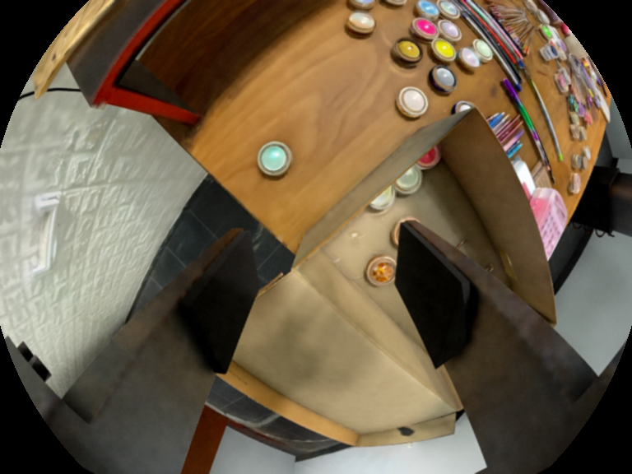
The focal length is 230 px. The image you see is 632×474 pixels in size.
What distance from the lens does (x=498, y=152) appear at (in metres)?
0.14

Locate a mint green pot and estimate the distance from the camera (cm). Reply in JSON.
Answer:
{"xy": [275, 159], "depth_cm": 23.0}

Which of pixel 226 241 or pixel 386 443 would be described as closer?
pixel 226 241

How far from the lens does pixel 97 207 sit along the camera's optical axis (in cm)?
42.0

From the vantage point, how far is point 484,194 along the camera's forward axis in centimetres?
20.3

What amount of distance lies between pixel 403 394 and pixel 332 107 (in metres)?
0.34

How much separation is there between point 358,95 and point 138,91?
22.8cm

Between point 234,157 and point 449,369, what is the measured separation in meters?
0.28

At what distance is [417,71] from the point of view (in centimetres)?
21.0

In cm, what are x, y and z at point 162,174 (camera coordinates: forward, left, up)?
(63.2, 52.7, 21.6)

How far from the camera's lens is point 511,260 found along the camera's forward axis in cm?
23.0

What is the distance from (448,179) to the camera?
240mm

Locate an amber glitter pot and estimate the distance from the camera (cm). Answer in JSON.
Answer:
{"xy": [381, 276], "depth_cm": 25.6}

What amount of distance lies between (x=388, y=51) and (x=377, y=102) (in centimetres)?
7.9

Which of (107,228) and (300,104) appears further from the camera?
(107,228)

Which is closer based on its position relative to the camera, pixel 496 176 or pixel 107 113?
pixel 496 176

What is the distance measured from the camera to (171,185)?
0.74m

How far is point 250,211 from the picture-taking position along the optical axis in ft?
0.87

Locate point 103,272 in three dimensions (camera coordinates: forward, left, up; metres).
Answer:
(0.635, 0.883, -0.149)
